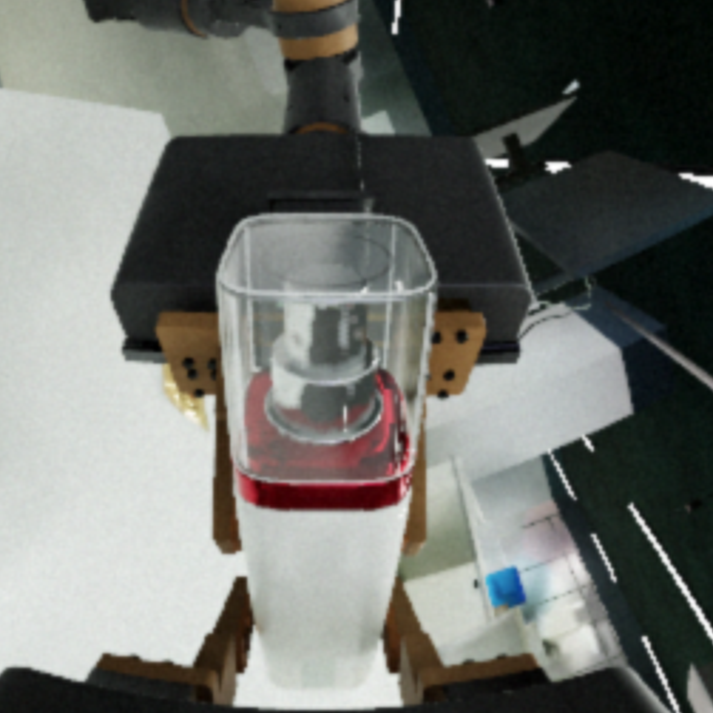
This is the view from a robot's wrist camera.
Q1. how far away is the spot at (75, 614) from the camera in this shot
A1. 23.3 cm

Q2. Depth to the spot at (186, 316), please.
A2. 15.1 cm

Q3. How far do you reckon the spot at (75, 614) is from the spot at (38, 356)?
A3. 15.0 cm

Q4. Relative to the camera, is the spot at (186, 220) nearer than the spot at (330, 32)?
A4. yep

